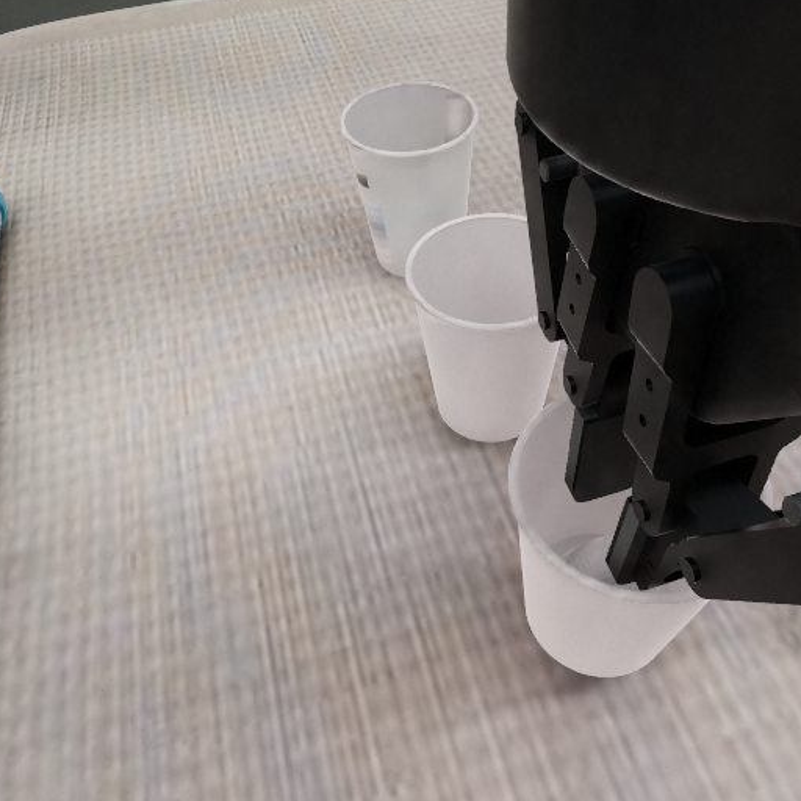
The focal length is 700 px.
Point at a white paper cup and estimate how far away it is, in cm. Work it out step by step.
Pixel: (391, 125)
Opposite edges: (359, 190), (470, 158)
Size in the image = sqrt((470 - 359)^2 + (190 - 158)^2) = 116 px
Real size ≈ 5.8 cm
Depth = focal length * real size / size in the image = 700 * 5.8 / 116 = 35.0 cm
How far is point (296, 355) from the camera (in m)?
0.361
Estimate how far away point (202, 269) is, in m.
0.407
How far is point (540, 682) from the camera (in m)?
0.255
